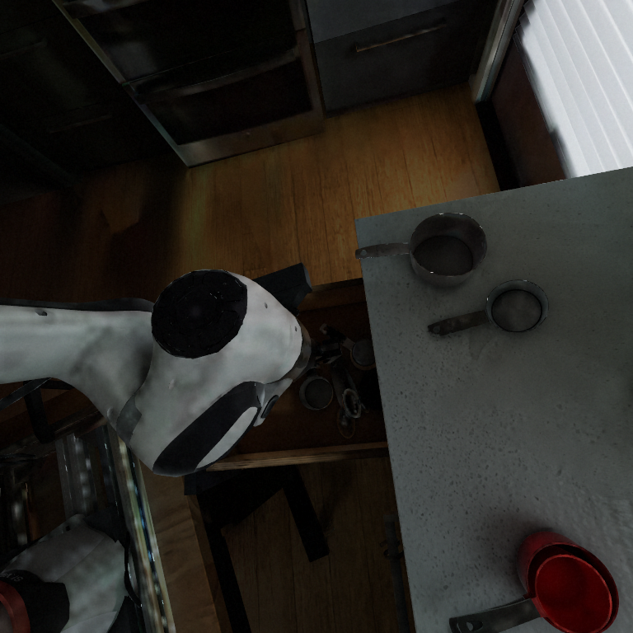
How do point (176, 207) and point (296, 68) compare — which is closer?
point (296, 68)

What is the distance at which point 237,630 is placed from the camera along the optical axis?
0.533m

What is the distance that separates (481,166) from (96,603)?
70.34 inches

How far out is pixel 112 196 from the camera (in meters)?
1.811

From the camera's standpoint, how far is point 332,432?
551 millimetres

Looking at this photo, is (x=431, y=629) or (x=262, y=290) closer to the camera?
(x=262, y=290)

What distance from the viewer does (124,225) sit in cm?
174.1

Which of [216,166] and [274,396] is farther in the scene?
[216,166]

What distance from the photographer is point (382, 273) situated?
0.444 m

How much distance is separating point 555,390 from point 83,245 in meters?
2.128

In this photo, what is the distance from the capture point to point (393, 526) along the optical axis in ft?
1.406

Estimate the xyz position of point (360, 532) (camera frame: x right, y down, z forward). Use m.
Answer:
(0.159, 0.779, 1.163)

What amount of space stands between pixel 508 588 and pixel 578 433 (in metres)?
0.177

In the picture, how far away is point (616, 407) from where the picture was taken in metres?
0.354

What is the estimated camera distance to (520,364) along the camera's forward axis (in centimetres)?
38.3

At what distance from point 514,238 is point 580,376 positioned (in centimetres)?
18.3

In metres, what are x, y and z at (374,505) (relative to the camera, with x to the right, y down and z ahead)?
(0.212, 0.690, 1.177)
